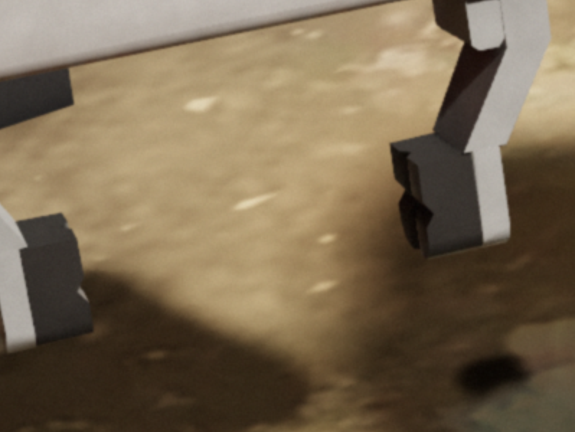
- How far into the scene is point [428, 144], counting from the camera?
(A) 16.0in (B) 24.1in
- (A)
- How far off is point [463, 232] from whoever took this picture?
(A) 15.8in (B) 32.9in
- (A)
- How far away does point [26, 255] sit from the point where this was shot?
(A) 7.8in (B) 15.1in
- (B)
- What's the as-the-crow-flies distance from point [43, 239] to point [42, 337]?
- 0.6in.
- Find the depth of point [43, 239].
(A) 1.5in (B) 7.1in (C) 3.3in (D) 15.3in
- (D)
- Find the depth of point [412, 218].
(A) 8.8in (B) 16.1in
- (B)
